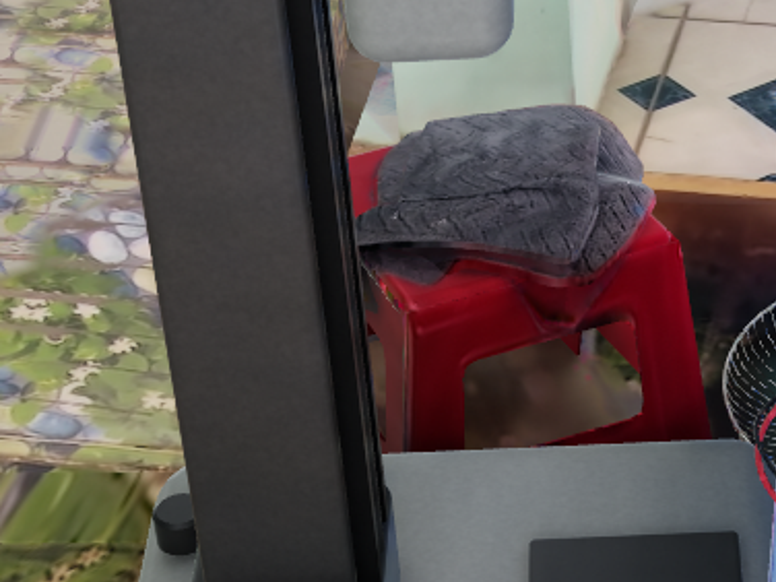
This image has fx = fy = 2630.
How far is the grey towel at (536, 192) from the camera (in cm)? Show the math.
Physical size ≈ 23.3 cm
Edge pixels: (377, 176), (653, 204)
Apparent size = √((653 - 377)² + (204 - 176)²) = 277 px
Depth = focal length · physical size / apparent size = 2630 · 23.3 / 277 = 221.2 cm
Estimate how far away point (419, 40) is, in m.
1.45
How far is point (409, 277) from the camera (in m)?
2.06
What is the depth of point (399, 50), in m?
1.46
